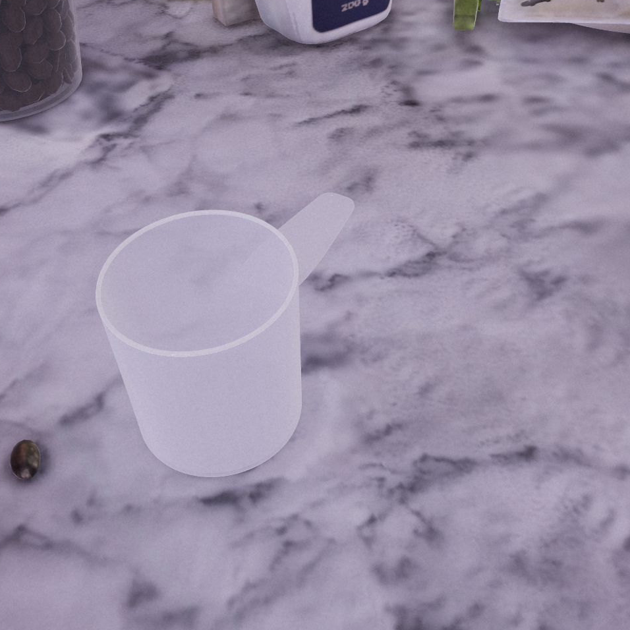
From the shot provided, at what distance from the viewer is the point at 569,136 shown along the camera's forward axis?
0.304 meters

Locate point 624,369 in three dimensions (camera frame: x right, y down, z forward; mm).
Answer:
(85, 15, 221)

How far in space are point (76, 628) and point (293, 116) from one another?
0.211m

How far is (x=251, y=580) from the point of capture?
182 mm

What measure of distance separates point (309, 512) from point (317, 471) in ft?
0.038

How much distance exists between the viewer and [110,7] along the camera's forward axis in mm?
400

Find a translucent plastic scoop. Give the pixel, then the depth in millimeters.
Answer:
(174,301), 213 millimeters

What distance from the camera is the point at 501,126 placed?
311 millimetres

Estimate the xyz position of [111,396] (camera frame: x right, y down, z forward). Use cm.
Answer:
(-5.6, 2.2, 22.1)

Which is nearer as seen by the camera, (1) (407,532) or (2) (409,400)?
(1) (407,532)

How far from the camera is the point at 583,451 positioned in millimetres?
203

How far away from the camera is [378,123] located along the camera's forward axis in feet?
1.034

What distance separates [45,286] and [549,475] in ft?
0.527

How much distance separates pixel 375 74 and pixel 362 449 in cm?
19.4

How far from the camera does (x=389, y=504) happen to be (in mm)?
194

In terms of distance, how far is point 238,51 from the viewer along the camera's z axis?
362 millimetres

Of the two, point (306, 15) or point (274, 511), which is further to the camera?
point (306, 15)

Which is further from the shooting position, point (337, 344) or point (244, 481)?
point (337, 344)
